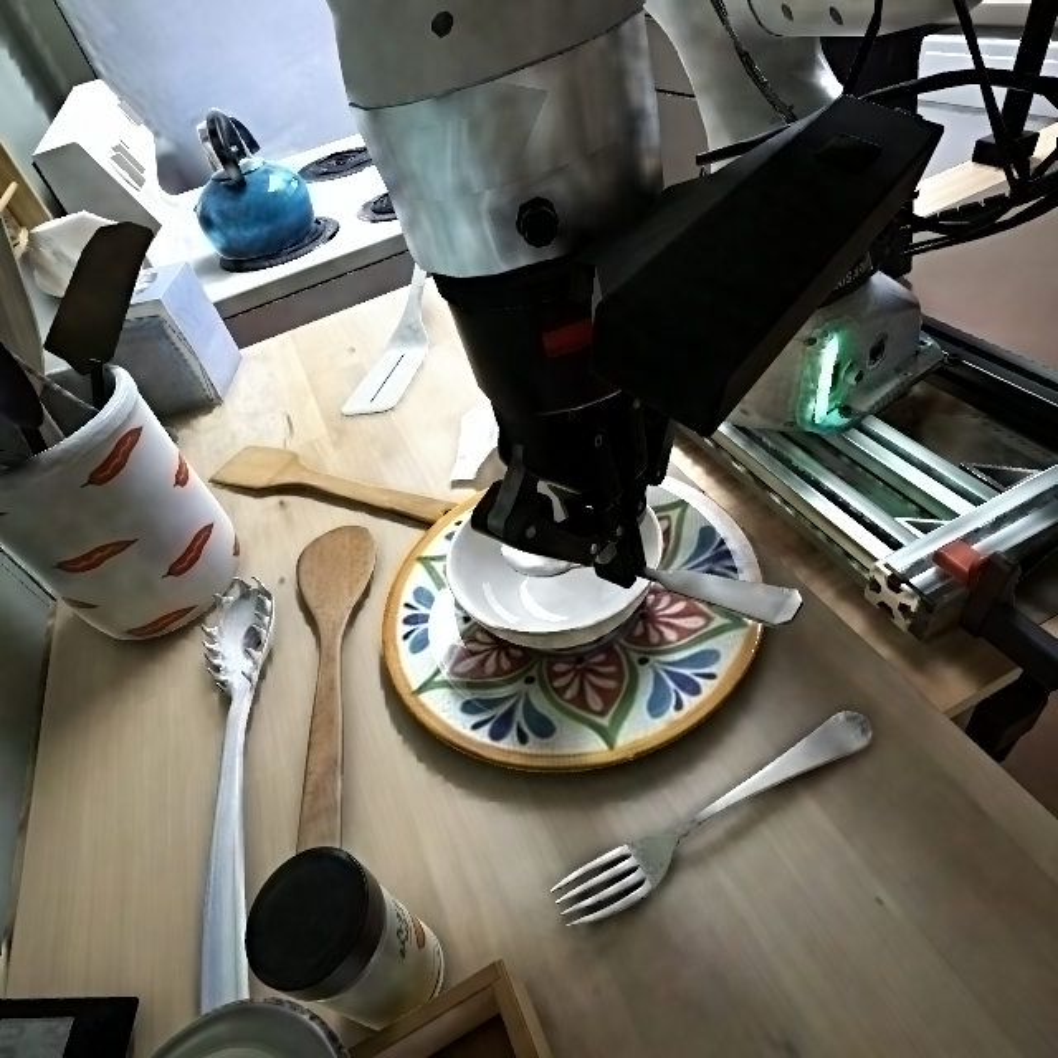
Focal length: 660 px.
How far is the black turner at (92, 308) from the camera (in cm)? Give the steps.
Actual size ≈ 12.2 cm
Opposite edges: (75, 369), (117, 223)
Apparent size = √((117 - 75)² + (369 - 223)²) = 152 px
Depth = focal length · actual size / apparent size = 660 · 12.2 / 152 = 53.0 cm
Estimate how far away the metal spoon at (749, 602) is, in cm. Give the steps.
Actual size ≈ 6.5 cm
Opposite edges: (661, 586), (799, 611)
Apparent size = √((799 - 661)² + (611 - 586)²) = 140 px
Depth = focal length · actual size / apparent size = 660 · 6.5 / 140 = 30.6 cm
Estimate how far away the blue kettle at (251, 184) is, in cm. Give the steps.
Actual size ≈ 15.4 cm
Opposite edges: (207, 184), (305, 184)
Apparent size = 305 - 207 = 98 px
Depth = focal length · actual size / apparent size = 660 · 15.4 / 98 = 103.7 cm
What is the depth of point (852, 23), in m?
0.376
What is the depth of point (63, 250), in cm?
67.3
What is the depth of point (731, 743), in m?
0.380
